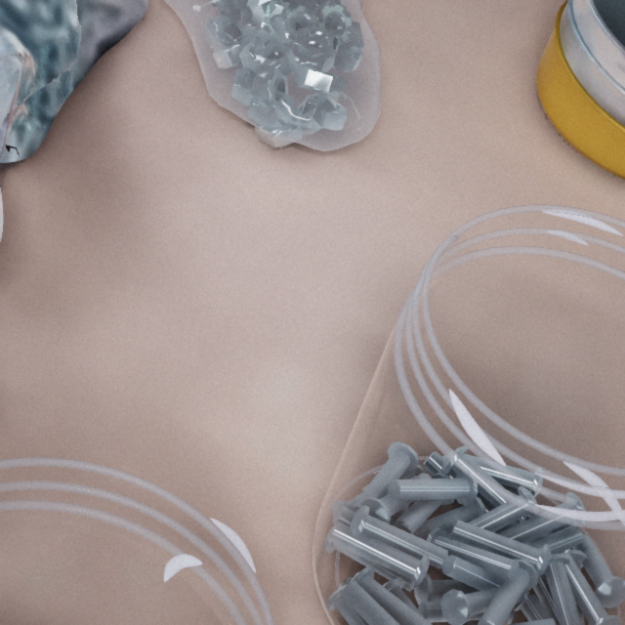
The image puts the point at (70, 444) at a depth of 0.504 m.
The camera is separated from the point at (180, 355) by 0.534 m.
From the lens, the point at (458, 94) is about 0.640 m away.
